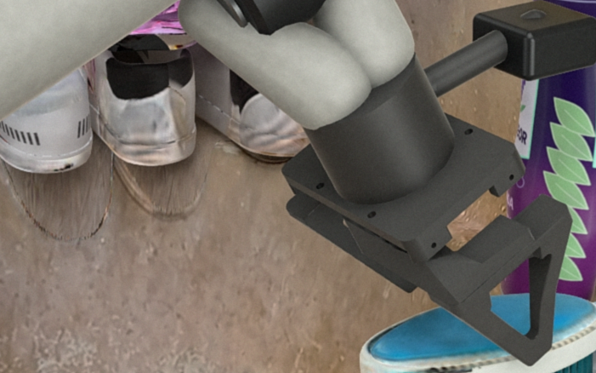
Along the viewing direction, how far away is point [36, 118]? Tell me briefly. 108.8 cm or so.
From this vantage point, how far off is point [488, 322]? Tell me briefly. About 69.7 cm.
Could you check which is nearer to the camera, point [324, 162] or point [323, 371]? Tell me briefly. Closer: point [324, 162]
